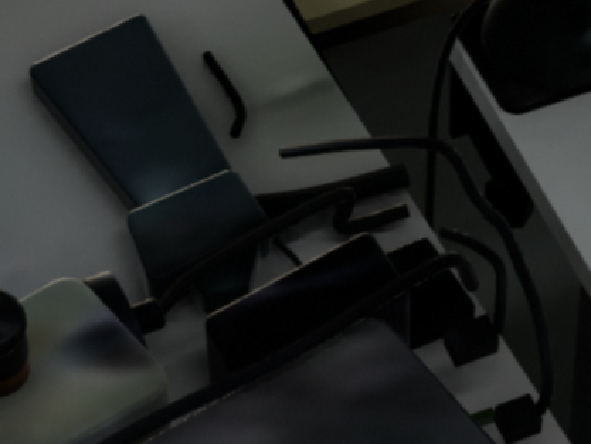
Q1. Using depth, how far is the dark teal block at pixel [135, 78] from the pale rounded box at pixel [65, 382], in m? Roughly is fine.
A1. 0.2 metres.

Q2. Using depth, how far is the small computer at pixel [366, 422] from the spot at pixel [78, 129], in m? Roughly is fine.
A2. 0.2 metres.

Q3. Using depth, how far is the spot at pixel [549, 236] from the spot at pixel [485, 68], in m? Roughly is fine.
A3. 0.9 metres.

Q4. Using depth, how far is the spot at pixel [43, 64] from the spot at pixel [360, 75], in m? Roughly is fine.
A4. 1.0 metres.

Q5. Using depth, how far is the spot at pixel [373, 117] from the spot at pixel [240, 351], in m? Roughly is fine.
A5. 1.1 metres.

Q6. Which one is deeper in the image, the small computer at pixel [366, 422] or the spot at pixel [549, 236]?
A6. The spot at pixel [549, 236].

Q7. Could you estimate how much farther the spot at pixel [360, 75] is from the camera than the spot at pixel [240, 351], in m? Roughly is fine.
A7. 1.1 metres.

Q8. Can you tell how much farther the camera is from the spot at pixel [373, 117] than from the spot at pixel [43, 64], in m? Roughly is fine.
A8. 0.9 metres.

